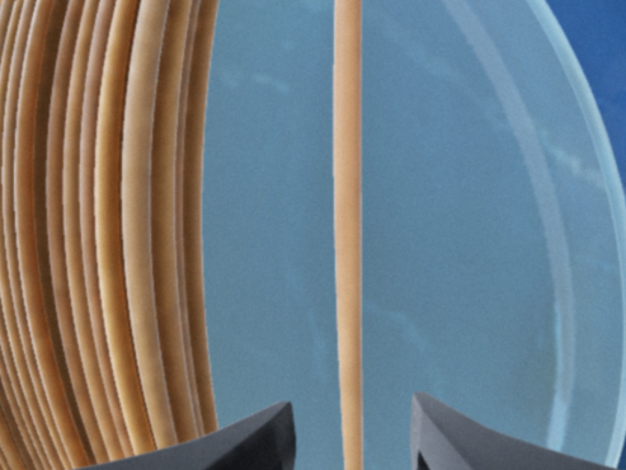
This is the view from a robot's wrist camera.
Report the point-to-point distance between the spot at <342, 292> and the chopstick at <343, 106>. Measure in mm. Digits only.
48
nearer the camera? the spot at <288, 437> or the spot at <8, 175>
spot at <288, 437>
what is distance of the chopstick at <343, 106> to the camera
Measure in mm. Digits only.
93
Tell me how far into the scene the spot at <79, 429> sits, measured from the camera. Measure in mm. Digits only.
109
